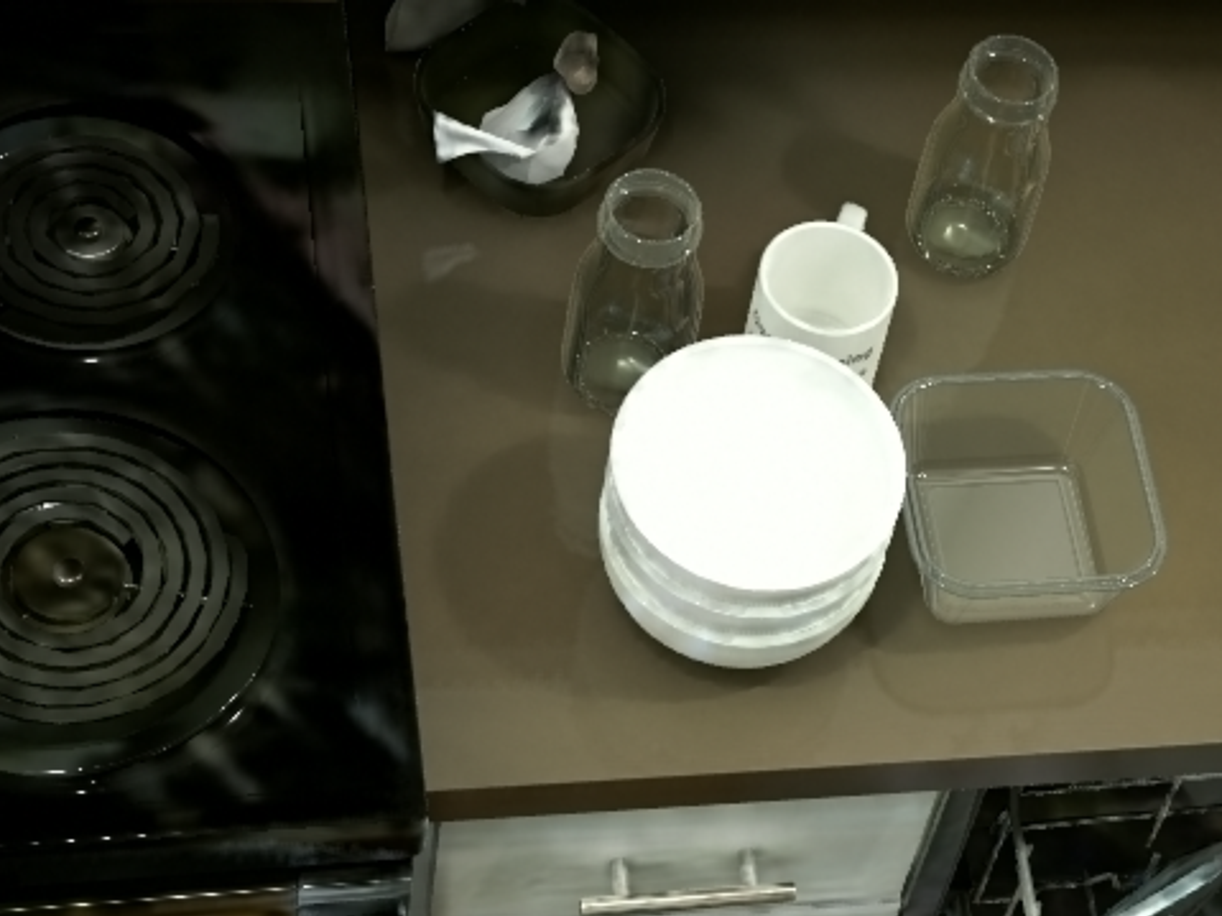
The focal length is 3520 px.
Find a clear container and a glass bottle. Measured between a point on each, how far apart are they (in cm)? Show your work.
Clear container: at (1075, 519), depth ≈ 210.0 cm
Glass bottle: at (633, 302), depth ≈ 199.0 cm
Difference in the image plane ≈ 28.1 cm
Depth difference = 210.0 − 199.0 = 11.0 cm
Straight-line distance = √(difference in the image plane² + depth difference²) = √(28.1² + 11.0²) = 30.2 cm
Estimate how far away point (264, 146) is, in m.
2.139
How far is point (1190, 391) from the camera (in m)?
2.174
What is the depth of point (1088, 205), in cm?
223.6
